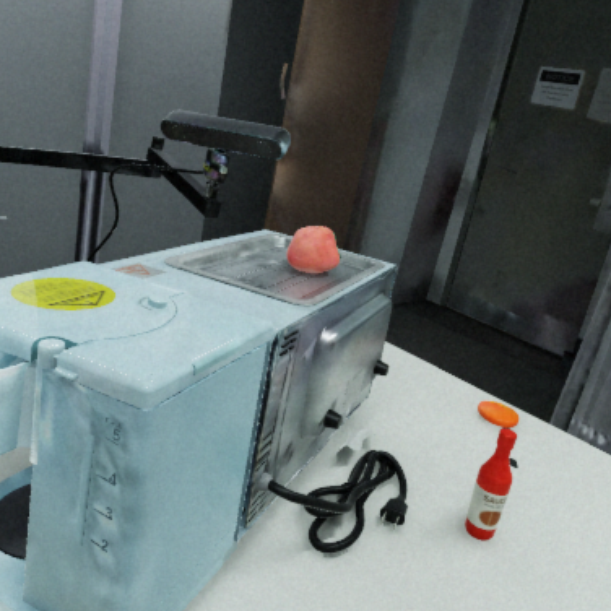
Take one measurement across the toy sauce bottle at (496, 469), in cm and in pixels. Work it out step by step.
Physical size ≈ 11.2 cm
Opposite edges: (476, 539), (509, 429)
Size in pixels = √((509 - 476)² + (539 - 429)²) = 115 px
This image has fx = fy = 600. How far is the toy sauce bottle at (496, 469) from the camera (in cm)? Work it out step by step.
Distance from the camera = focal length × physical size / size in pixels = 600 × 11.2 / 115 = 58.4 cm
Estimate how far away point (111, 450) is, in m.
0.315
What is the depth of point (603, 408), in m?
1.920
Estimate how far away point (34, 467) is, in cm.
34.0
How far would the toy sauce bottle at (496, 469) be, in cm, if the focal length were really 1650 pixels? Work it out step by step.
Distance from the camera = focal length × physical size / size in pixels = 1650 × 11.2 / 115 = 160.7 cm
